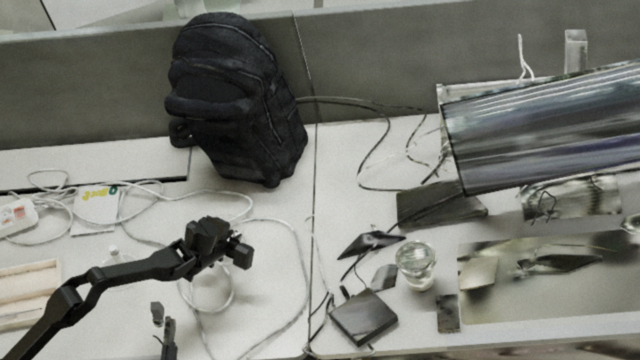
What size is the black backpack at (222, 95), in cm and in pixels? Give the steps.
Actual size ≈ 34.2 cm
Opposite edges: (171, 86), (298, 109)
Size in the image = √((298 - 171)² + (109 - 86)²) = 129 px
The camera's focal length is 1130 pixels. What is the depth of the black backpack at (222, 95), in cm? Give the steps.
Distance from the camera = focal length × actual size / size in the image = 1130 × 34.2 / 129 = 299.6 cm
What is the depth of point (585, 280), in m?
2.837
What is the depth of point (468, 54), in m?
3.010
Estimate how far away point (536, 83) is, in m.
2.593
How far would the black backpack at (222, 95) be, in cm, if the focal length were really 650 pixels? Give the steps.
Distance from the camera = focal length × actual size / size in the image = 650 × 34.2 / 129 = 172.3 cm
